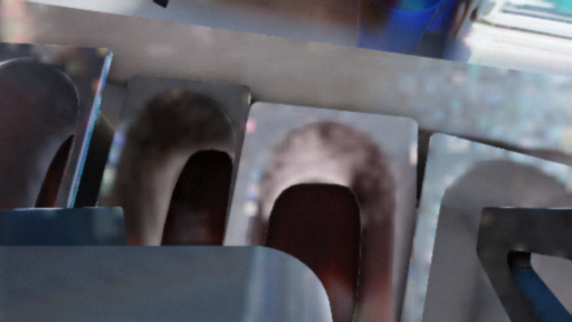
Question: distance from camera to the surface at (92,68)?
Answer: 245 millimeters.

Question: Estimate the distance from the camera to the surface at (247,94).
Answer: 246 millimeters.

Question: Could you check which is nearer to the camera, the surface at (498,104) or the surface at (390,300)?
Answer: The surface at (390,300).

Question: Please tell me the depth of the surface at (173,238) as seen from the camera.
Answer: 288 millimeters.

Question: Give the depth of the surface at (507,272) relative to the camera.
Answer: 94 millimeters.

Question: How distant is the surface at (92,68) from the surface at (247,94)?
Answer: 100 millimeters.

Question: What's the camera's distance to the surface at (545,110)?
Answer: 246 millimeters.

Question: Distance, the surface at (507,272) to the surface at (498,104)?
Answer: 187 millimeters.

